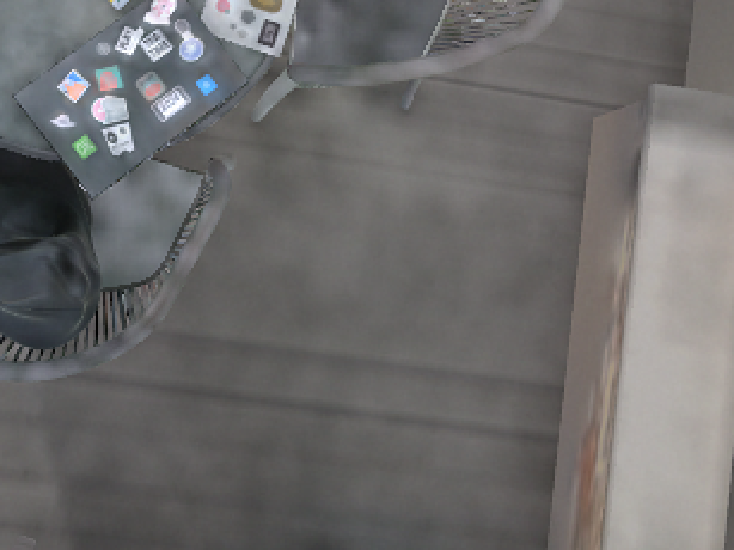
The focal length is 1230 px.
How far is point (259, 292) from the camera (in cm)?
302.1
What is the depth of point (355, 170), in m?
3.08
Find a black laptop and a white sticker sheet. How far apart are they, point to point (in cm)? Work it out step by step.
Black laptop: at (168, 77), depth ≈ 226.7 cm
White sticker sheet: at (257, 8), depth ≈ 232.8 cm
Offset in the image plane ≈ 21.1 cm
Depth offset = 232.8 - 226.7 = 6.1 cm
Distance = √(offset in the image plane² + depth offset²) = √(21.1² + 6.1²) = 22.0 cm
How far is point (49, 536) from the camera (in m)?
2.91
